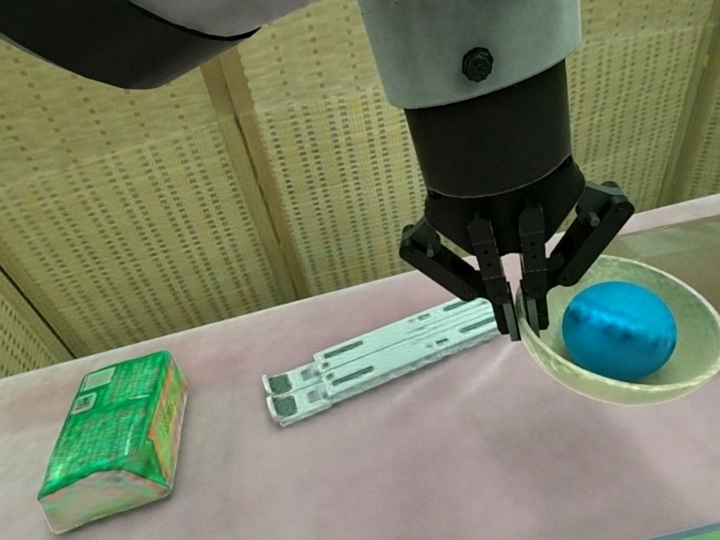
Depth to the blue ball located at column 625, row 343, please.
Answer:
approx. 24.8 cm
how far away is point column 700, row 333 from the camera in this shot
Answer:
approx. 26.5 cm
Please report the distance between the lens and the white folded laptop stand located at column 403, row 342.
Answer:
approx. 45.6 cm
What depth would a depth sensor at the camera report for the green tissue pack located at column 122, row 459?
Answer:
approx. 35.2 cm
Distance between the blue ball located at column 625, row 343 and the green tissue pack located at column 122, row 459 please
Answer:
approx. 38.9 cm
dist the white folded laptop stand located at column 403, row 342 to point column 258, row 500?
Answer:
approx. 20.4 cm
